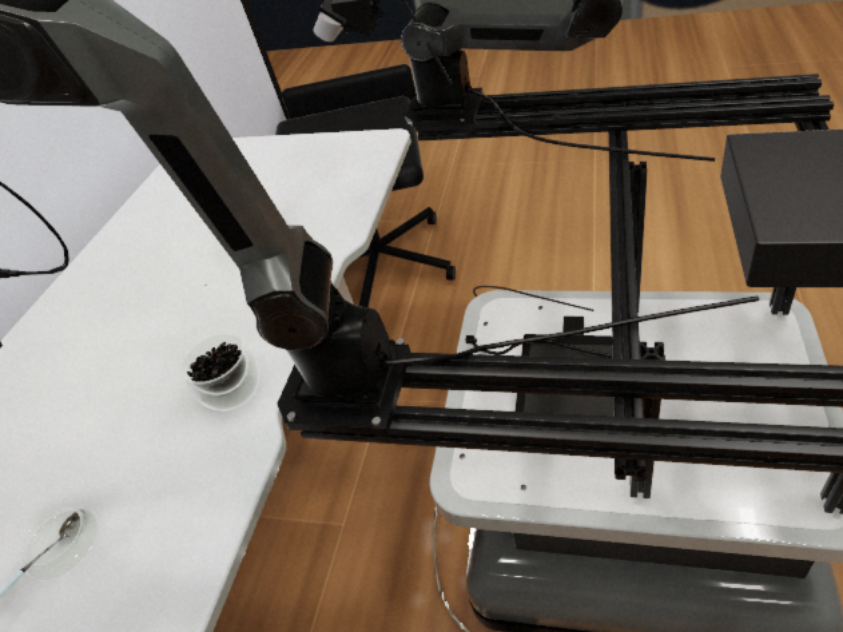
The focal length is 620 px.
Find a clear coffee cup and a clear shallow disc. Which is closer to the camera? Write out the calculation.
Clear coffee cup: at (225, 394), depth ≈ 83.8 cm
Clear shallow disc: at (55, 557), depth ≈ 72.5 cm
Compare the depths: 72.5 < 83.8
Answer: clear shallow disc
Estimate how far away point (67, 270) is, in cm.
119.5
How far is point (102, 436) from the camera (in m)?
0.88
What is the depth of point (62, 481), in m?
0.83
